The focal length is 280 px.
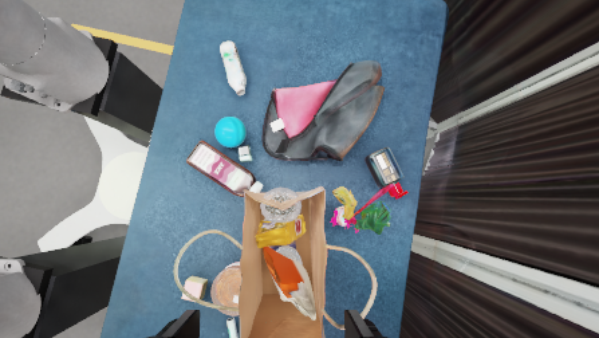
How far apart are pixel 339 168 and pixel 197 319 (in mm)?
475

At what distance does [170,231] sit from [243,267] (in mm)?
309

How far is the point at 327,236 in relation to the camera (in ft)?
1.92

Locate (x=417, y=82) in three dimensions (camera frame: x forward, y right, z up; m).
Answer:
(0.631, 0.258, 0.190)

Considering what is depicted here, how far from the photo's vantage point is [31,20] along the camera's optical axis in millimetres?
436

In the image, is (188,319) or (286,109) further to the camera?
(286,109)

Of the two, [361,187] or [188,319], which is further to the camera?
[361,187]

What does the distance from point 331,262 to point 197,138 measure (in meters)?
0.39

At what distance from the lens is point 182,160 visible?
1.958ft

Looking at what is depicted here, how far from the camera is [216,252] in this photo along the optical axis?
0.58 m

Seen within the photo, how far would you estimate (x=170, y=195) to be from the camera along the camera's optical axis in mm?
587

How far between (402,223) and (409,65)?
347 mm

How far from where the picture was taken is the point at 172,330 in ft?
0.44

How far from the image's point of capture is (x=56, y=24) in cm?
50.7

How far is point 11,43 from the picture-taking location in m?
0.42

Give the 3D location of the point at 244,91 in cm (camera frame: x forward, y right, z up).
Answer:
(59.8, -11.8, 16.4)
